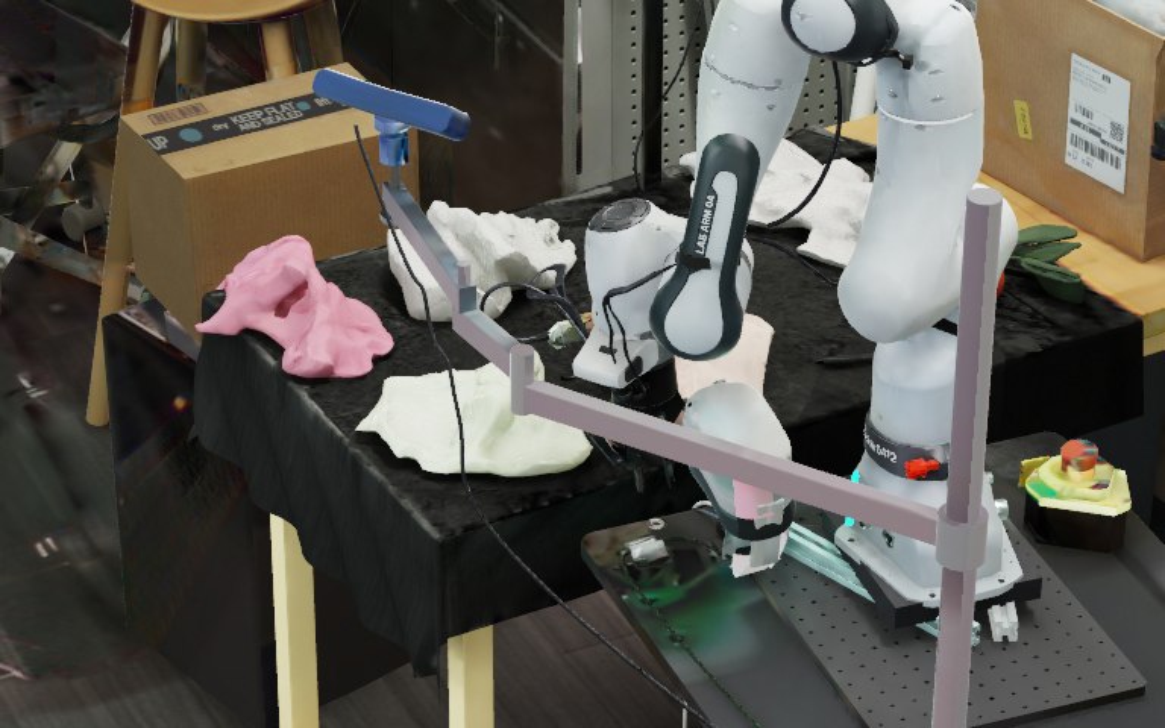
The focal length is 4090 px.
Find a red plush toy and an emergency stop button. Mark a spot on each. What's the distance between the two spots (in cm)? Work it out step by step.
Red plush toy: at (1026, 257), depth ≈ 494.8 cm
Emergency stop button: at (1053, 510), depth ≈ 454.6 cm
Difference in the image plane ≈ 29.2 cm
Depth difference = 494.8 - 454.6 = 40.2 cm
Straight-line distance = √(difference in the image plane² + depth difference²) = √(29.2² + 40.2²) = 49.7 cm
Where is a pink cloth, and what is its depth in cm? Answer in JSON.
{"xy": [269, 275], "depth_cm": 486.6}
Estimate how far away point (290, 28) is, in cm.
590.8
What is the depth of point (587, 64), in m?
5.810
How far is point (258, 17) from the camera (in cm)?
583.9
